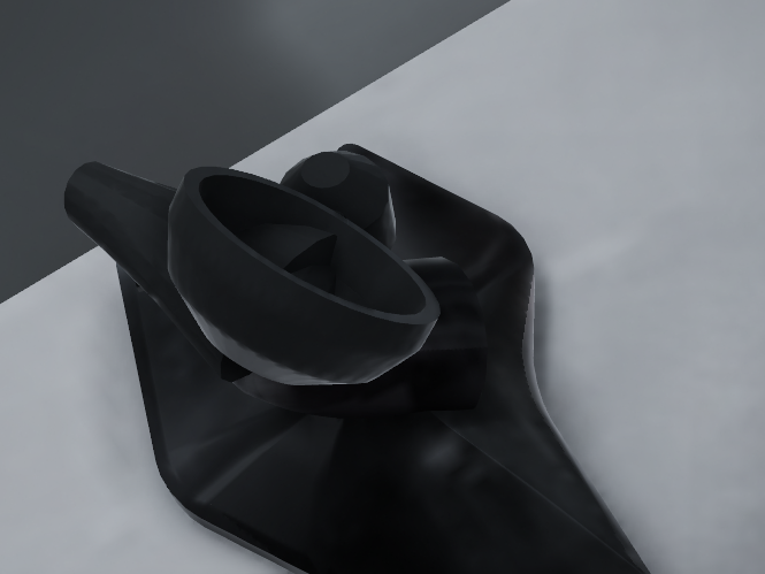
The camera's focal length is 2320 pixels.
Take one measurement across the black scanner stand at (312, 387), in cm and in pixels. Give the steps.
Physical size ≈ 10.6 cm
Endpoints: (153, 445), (533, 309)
Size in pixels = √((533 − 153)² + (445 − 309)²) = 404 px
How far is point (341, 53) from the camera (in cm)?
169.3
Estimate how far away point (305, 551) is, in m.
0.58
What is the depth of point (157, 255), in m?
0.47
